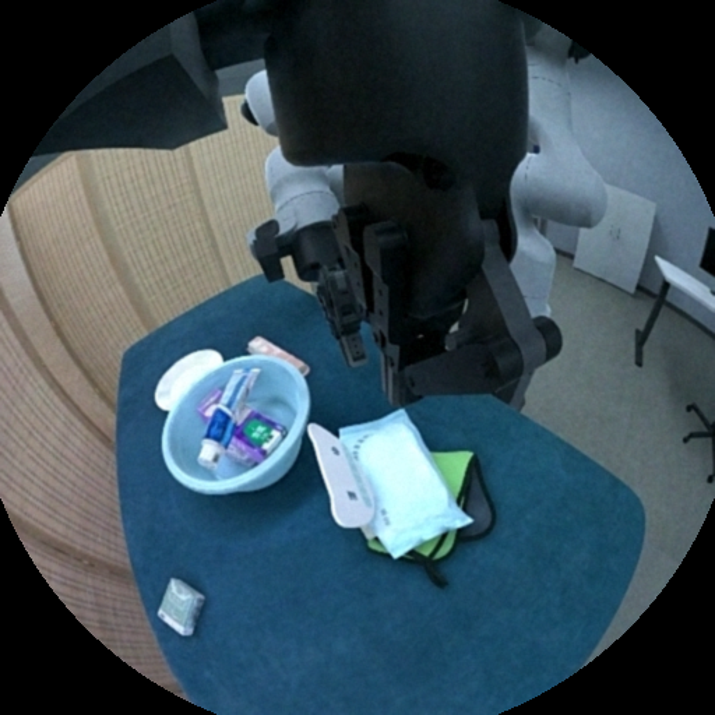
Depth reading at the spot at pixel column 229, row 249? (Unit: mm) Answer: Approximately 1247 millimeters.
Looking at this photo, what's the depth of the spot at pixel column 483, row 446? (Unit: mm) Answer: Approximately 355 millimeters.
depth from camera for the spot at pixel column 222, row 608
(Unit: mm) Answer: Approximately 203 millimeters.
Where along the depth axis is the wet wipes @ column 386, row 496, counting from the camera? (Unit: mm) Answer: Approximately 265 millimeters.
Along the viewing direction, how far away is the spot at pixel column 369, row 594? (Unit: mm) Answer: Approximately 224 millimeters.
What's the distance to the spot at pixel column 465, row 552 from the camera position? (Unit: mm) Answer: Approximately 246 millimeters.
